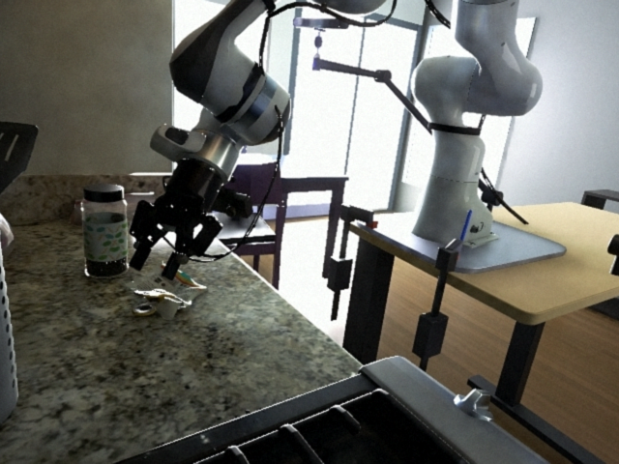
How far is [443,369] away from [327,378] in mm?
1785

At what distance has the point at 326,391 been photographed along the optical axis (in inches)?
19.12

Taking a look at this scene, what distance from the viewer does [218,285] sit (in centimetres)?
72.8

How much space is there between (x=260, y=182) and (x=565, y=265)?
1349 millimetres

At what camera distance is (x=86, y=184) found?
3.162 feet

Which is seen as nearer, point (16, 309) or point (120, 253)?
point (16, 309)

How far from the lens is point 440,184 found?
902mm

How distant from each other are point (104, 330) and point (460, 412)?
1.504 feet

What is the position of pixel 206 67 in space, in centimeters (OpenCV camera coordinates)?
(-13.4, -21.4, 54.9)

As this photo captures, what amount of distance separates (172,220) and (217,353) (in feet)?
0.68

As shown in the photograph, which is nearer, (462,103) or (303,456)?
(303,456)

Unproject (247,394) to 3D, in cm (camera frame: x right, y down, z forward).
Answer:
(-7.1, 18.4, 47.8)

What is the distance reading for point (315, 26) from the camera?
122.3 cm

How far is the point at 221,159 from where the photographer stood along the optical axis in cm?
64.4

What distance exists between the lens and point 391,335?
235.9 centimetres

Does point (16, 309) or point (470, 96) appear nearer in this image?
point (16, 309)

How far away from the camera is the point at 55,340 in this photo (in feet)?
1.76
